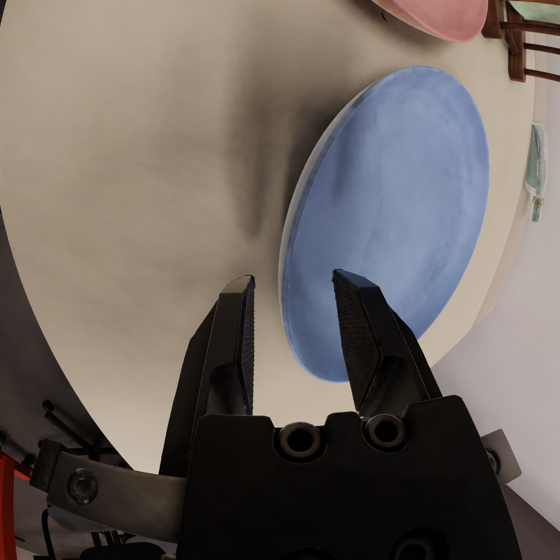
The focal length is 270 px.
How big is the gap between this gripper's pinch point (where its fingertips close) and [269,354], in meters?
0.061

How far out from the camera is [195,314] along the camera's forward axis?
0.114 meters

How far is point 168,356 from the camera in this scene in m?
0.116

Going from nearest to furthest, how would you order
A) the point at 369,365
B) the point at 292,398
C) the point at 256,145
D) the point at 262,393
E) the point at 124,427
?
the point at 369,365, the point at 256,145, the point at 124,427, the point at 262,393, the point at 292,398

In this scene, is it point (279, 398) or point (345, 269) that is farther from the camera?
point (279, 398)

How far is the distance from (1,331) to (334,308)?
1148 millimetres

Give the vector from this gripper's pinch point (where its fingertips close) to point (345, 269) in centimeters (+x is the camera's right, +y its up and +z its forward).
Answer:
(3.0, 0.8, 3.7)

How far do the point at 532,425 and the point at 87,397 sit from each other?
38.91 inches

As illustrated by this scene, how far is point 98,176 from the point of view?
6.9 cm

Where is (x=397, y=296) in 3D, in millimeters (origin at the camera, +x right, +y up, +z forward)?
(88, -12, 192)

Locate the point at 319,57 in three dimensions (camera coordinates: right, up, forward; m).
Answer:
(0.016, 0.091, 0.085)

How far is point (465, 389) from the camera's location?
2.291 ft

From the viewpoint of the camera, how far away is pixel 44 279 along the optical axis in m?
0.072

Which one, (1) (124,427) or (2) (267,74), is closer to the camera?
(2) (267,74)

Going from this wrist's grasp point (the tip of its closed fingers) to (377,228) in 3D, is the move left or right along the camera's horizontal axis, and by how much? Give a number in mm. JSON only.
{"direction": "right", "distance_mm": 49}

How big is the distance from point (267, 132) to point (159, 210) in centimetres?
4.9

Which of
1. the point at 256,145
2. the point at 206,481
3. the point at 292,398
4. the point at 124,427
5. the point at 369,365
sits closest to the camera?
the point at 206,481

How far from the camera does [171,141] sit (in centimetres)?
7.7

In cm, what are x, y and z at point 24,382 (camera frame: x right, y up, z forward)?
(-105.7, -42.5, 72.1)

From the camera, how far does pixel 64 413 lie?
2.887 feet

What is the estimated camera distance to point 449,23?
0.286ft

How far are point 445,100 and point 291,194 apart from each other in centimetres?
11.1

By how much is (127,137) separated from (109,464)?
1.875 meters

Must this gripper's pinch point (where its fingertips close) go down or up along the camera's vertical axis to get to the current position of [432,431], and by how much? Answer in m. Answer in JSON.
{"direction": "down", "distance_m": 0.016}

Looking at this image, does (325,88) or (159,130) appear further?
(325,88)

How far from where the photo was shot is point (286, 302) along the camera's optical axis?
9.6 cm

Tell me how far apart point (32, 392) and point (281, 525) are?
1.372 m
